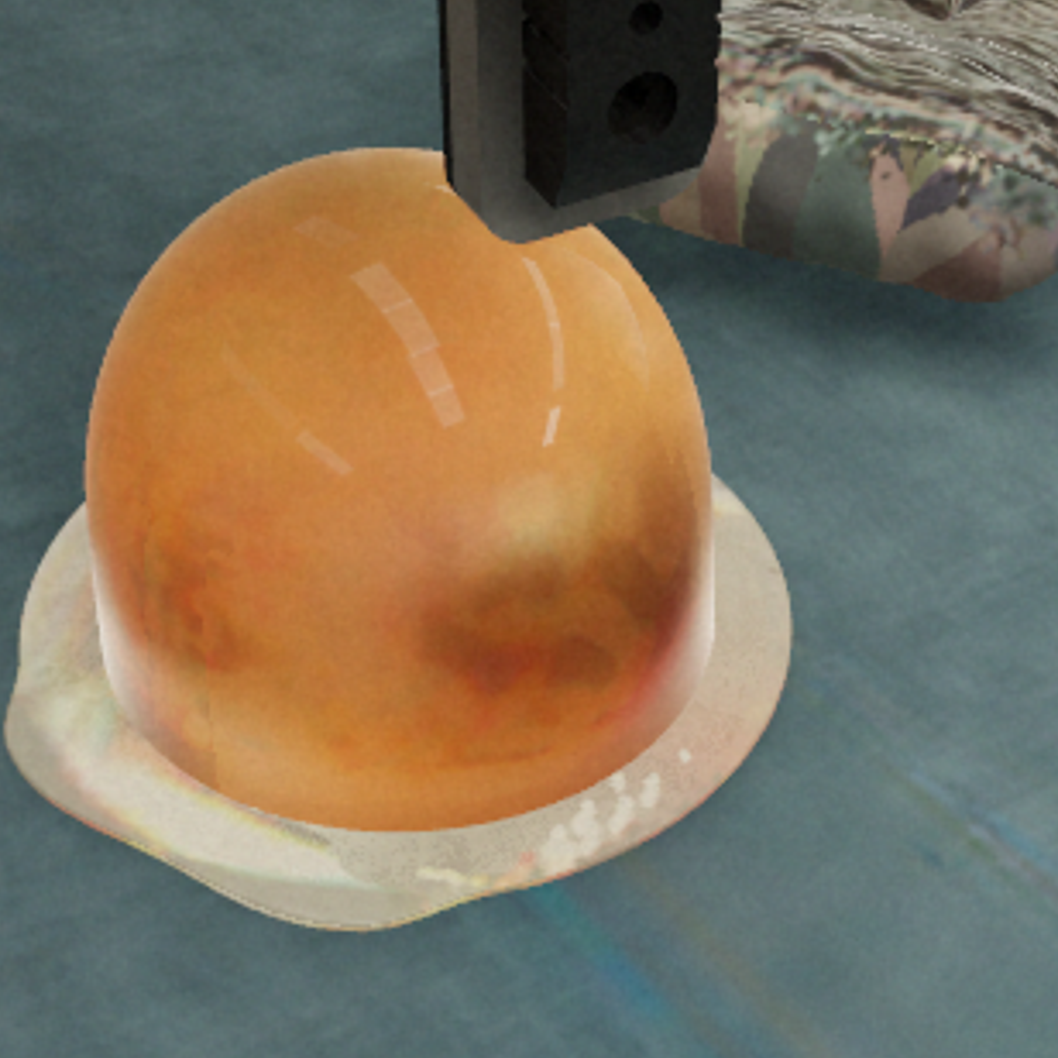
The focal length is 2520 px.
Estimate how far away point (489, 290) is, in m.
0.26
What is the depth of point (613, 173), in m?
0.20
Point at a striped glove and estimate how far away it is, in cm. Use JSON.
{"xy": [881, 63], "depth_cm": 33.7}
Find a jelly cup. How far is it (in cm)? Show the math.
Pixel: (420, 534)
Opposite edges: (93, 403), (758, 736)
Apparent size = √((758 − 93)² + (736 − 403)²) = 744 px
True size ≈ 8.3 cm
Depth = focal length × true size ÷ apparent size = 2520 × 8.3 ÷ 744 = 28.1 cm
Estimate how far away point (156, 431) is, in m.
0.26
